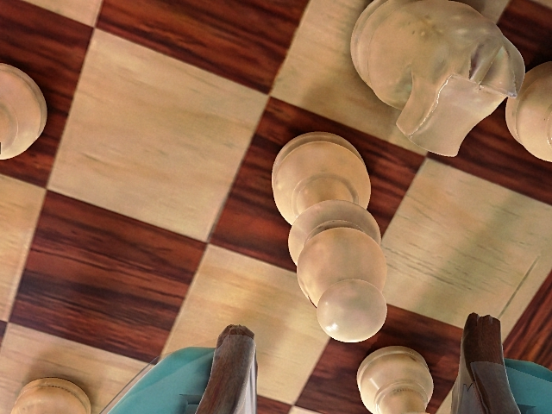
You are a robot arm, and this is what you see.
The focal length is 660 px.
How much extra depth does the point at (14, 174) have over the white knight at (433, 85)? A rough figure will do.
Approx. 4 centimetres
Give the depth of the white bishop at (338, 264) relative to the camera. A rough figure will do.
Approx. 8 centimetres
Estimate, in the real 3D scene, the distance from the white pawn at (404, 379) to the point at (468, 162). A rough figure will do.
Approx. 4 centimetres
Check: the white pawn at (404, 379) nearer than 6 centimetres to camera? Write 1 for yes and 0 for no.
0
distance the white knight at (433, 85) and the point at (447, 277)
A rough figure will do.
Approx. 6 centimetres
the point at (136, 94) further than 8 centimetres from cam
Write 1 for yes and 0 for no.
1
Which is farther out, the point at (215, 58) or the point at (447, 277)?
The point at (447, 277)
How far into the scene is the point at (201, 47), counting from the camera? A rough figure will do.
Approx. 11 centimetres
